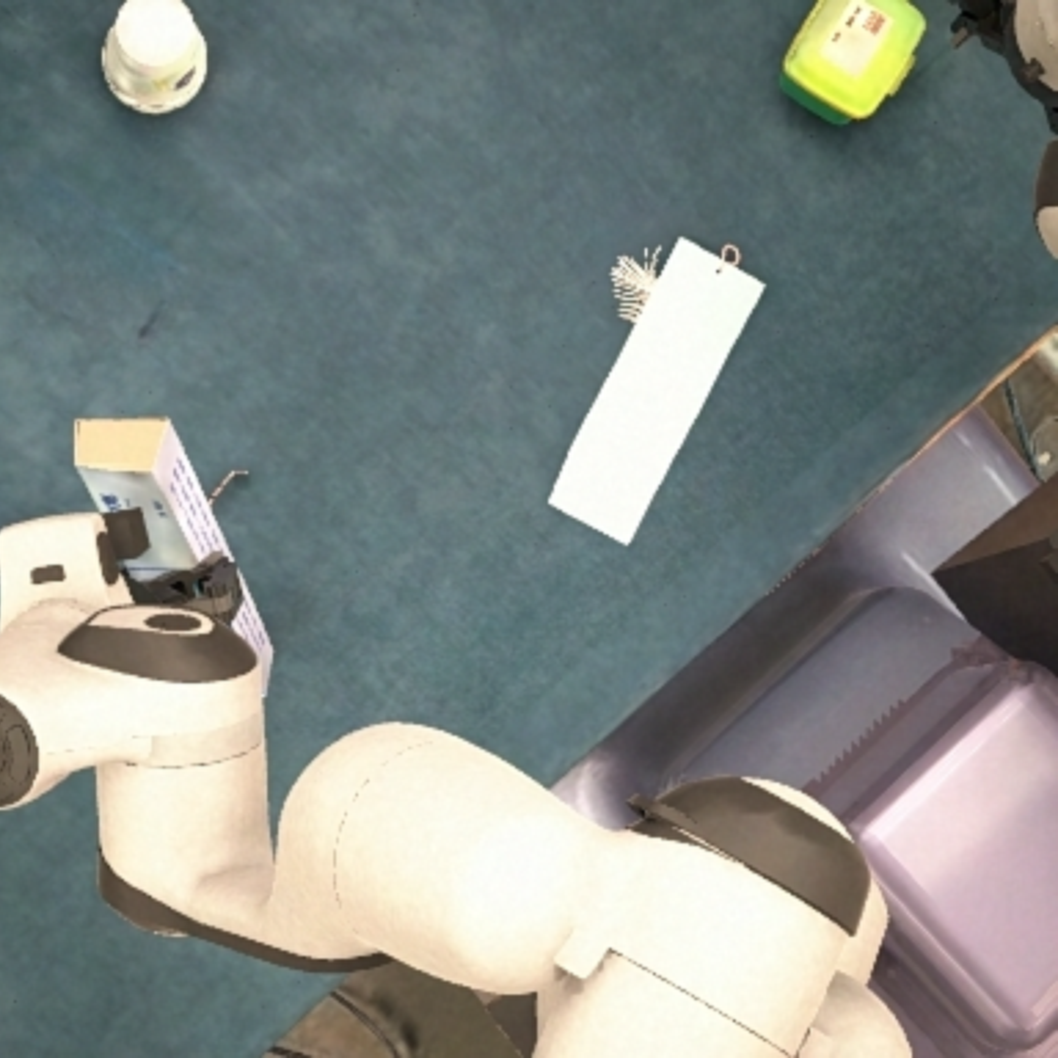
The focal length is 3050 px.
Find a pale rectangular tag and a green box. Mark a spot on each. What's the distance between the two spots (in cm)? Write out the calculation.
Pale rectangular tag: pixel (626, 433), depth ≈ 213.5 cm
Green box: pixel (819, 73), depth ≈ 209.6 cm
Difference in the image plane ≈ 27.8 cm
Depth difference = 213.5 - 209.6 = 3.9 cm
Total distance = √(difference in the image plane² + depth difference²) = √(27.8² + 3.9²) = 28.1 cm
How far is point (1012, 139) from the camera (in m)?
2.172
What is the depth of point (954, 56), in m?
2.175
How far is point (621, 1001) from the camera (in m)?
1.400
